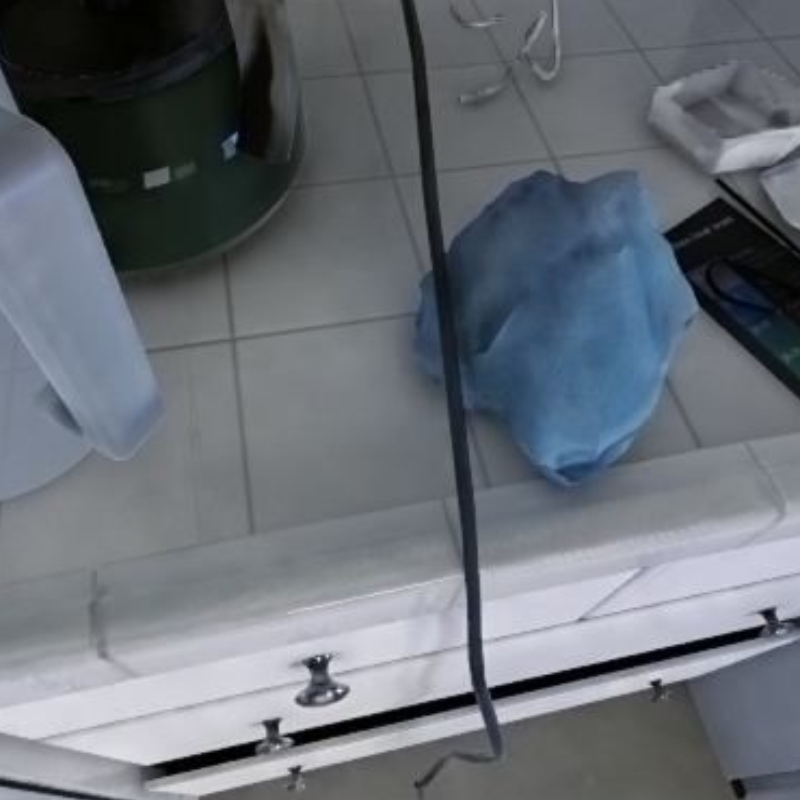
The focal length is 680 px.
The camera sees the white tray @ (725, 124) at a depth of 48.4cm.
Of the drawer @ (178, 777) and the blue cloth @ (552, 292), the camera is closer to the blue cloth.
A gripper closing on the white tray @ (725, 124) needs an opening of about 10.3cm.
